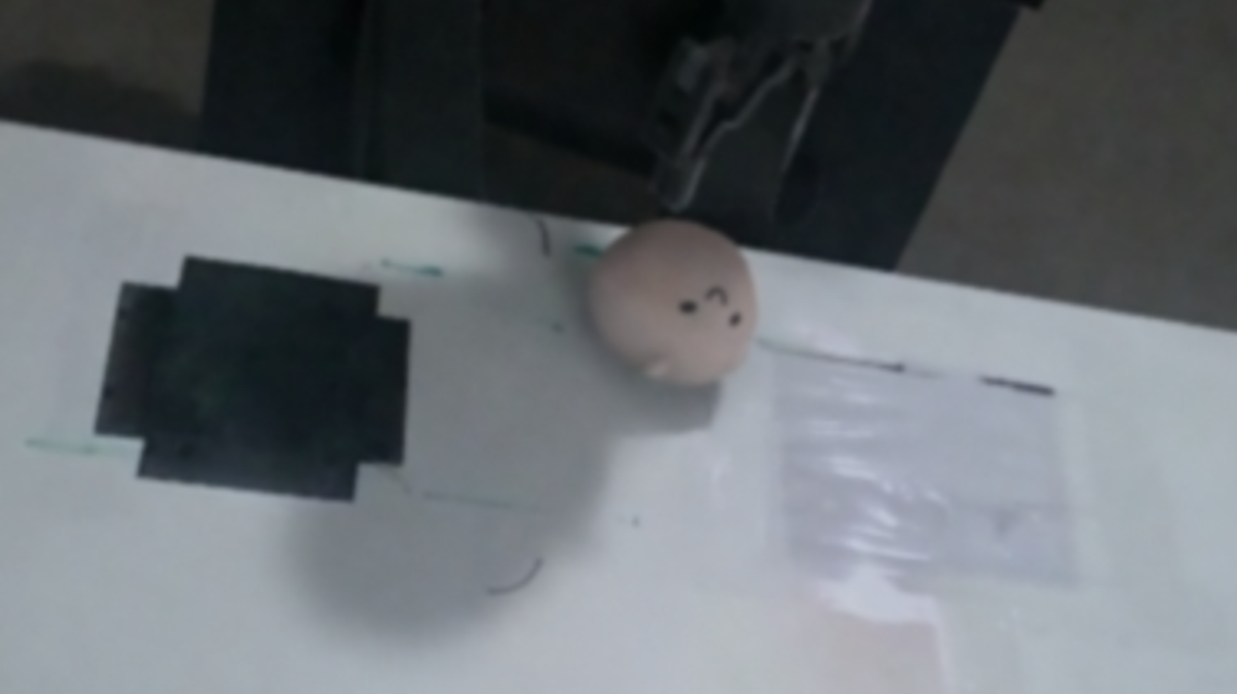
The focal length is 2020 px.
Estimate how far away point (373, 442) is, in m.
1.045
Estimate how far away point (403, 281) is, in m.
1.123
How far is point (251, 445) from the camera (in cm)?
102.0
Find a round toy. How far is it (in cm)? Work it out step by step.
Position in the image: (672, 320)
Endpoints: (588, 302), (756, 302)
Size in the image = 756 - 588 = 168 px
Actual size ≈ 9.1 cm
Depth = focal length * actual size / size in the image = 2020 * 9.1 / 168 = 109.4 cm
